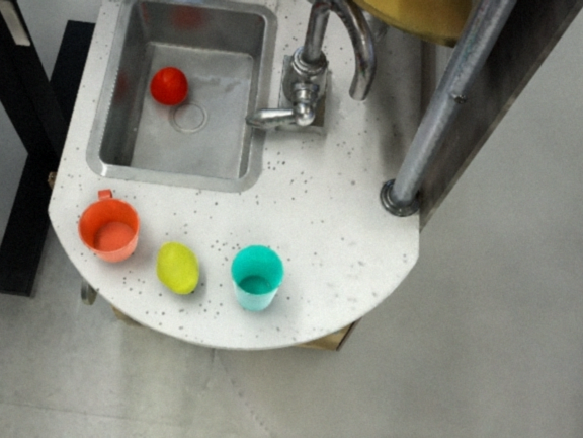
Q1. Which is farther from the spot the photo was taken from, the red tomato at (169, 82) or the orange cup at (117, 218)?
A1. the red tomato

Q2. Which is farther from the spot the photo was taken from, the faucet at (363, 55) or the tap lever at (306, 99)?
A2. the tap lever

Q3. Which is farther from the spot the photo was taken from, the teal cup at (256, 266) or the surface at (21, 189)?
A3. the surface at (21, 189)

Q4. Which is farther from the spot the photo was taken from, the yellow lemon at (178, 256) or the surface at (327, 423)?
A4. the surface at (327, 423)

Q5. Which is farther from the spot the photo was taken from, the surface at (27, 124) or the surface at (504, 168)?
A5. the surface at (504, 168)

